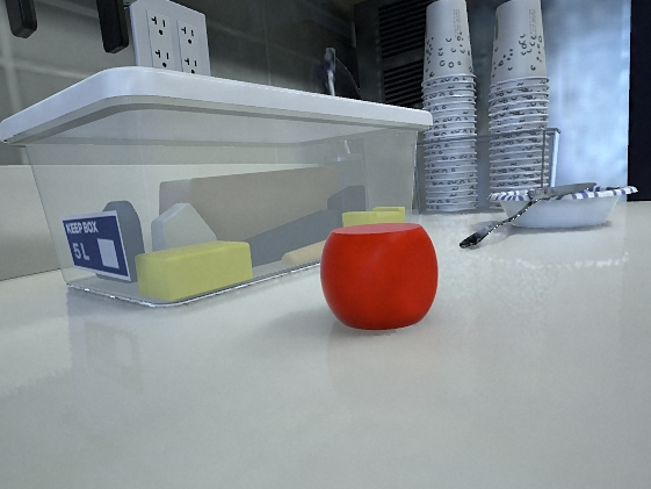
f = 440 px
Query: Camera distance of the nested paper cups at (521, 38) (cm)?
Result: 65.4 cm
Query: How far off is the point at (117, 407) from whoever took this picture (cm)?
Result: 14.1 cm
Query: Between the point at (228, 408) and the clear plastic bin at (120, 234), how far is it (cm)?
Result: 16.3 cm
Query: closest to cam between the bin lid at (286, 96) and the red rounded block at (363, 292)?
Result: the red rounded block
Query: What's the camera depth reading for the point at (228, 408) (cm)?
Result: 13.4 cm
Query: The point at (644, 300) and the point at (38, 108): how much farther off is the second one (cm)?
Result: 6.9 cm
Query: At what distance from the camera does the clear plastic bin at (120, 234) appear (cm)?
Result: 25.8 cm
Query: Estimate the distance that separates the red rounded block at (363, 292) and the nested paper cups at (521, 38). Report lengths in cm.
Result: 63.1 cm
